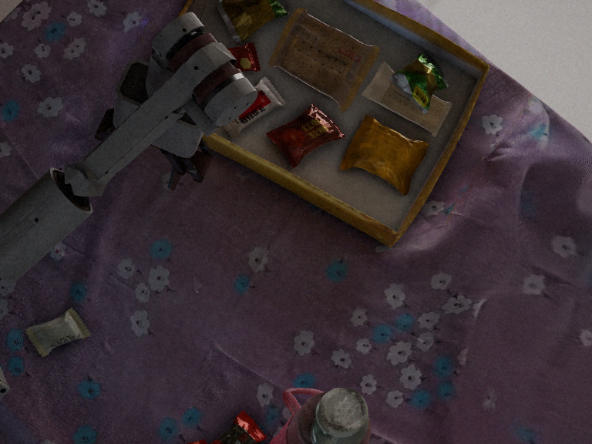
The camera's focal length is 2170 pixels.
Q: How far does the camera sit from the yellow snack bag @ (367, 150)? No need to be exact. Reply in plain English.
A: I'd estimate 2.3 meters.
Q: what is distance of the brown cracker packet @ (310, 38) to the camera
No need to be exact. Reply in plain English.
A: It's roughly 2.3 meters from the lens.
Q: Checking: how far is the point at (201, 25) from the small white packet @ (62, 325)? No need to be exact. Reply in plain English.
A: Roughly 0.4 meters.
